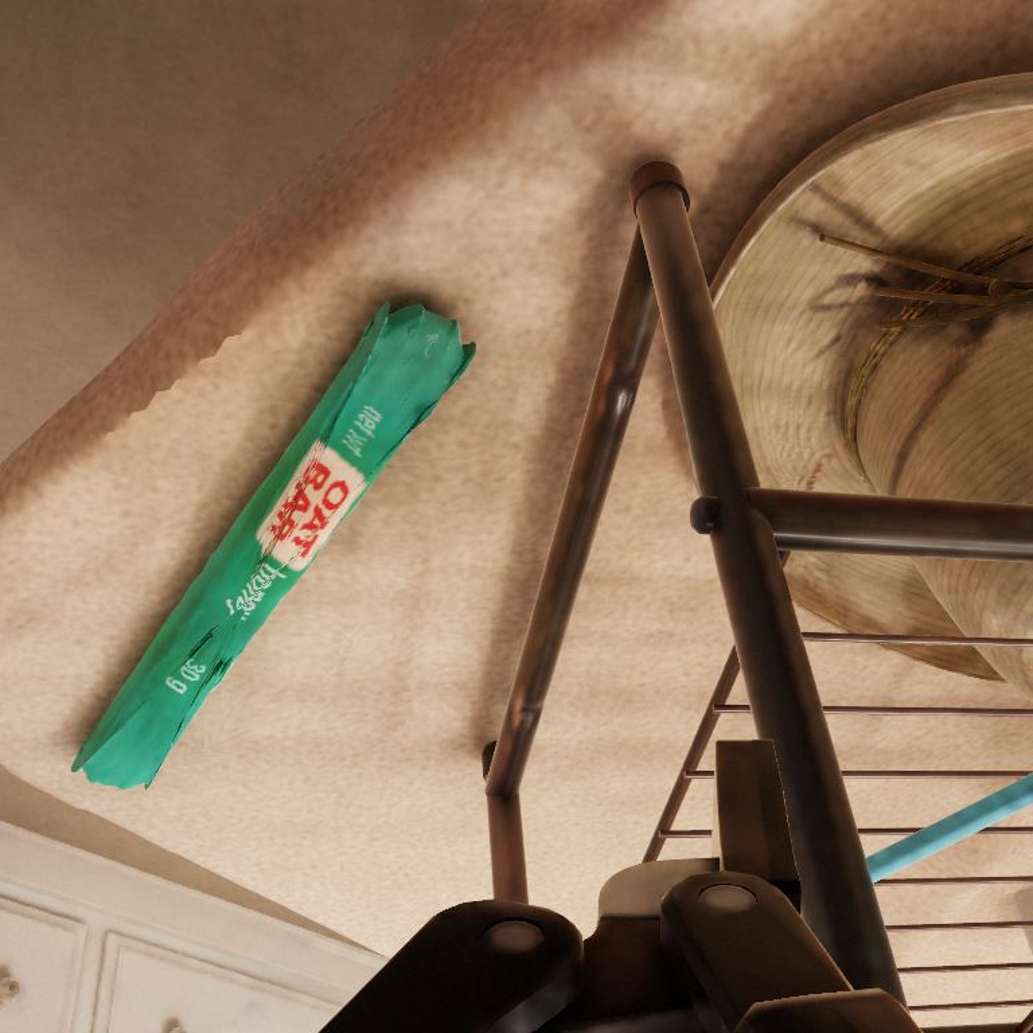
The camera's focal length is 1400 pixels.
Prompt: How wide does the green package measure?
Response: 0.029 meters.

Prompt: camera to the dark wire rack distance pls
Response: 0.301 meters.

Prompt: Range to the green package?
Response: 0.492 meters.

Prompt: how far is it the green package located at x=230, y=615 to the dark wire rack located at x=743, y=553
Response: 0.257 meters.

